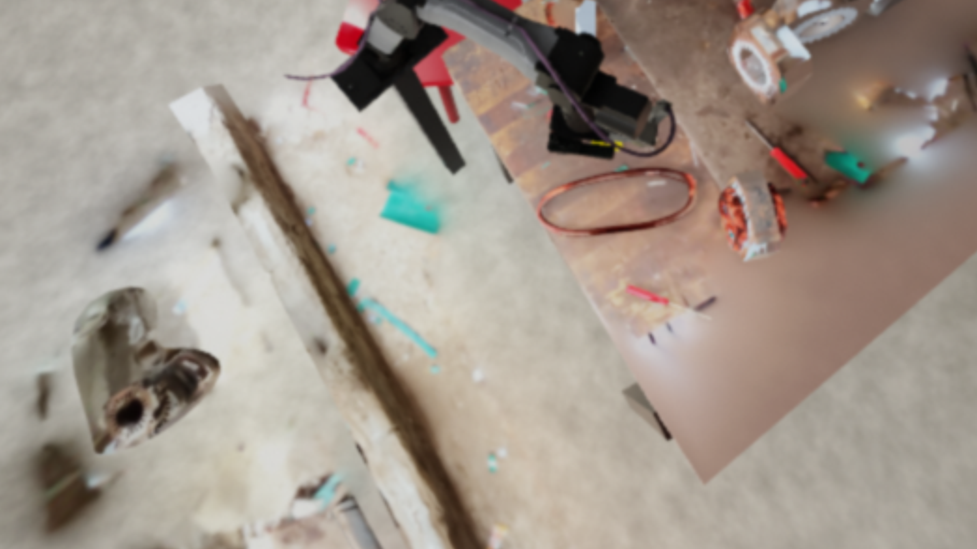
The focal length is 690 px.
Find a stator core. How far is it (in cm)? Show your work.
Position in the image: (761, 49)
Endpoints: (740, 20), (795, 92)
Apparent size = √((795 − 740)² + (92 − 20)²) = 91 px
Physical size ≈ 15.6 cm
Distance = focal length × physical size ÷ apparent size = 690 × 15.6 ÷ 91 = 118.3 cm
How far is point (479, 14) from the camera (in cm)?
86.9
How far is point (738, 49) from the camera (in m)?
1.169
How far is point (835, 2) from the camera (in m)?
1.091
